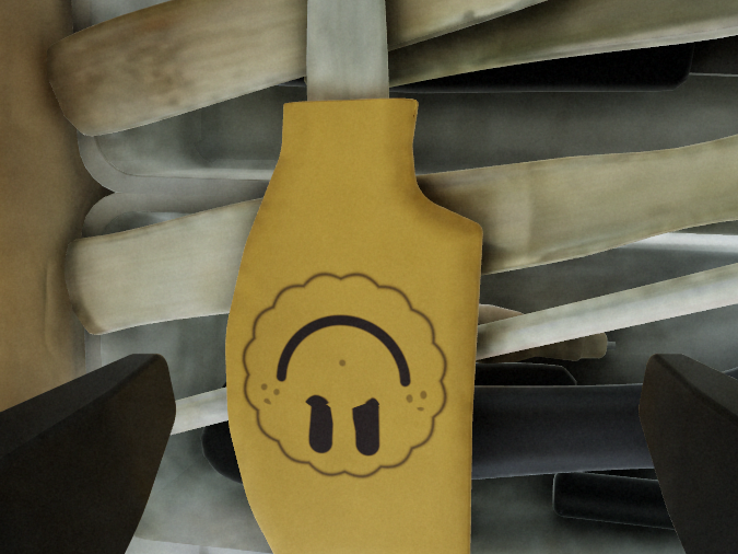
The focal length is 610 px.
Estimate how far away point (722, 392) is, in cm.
6.8
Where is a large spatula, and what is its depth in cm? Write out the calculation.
Position in the image: (317, 450)
Edges: (236, 285), (479, 294)
Apparent size = √((479 - 236)² + (294 - 285)²) = 243 px
Real size ≈ 5.7 cm
Depth = focal length · real size / apparent size = 610 · 5.7 / 243 = 14.3 cm
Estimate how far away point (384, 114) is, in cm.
13.1
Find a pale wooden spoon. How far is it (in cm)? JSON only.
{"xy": [664, 300], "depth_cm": 13.5}
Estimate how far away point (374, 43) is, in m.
0.132
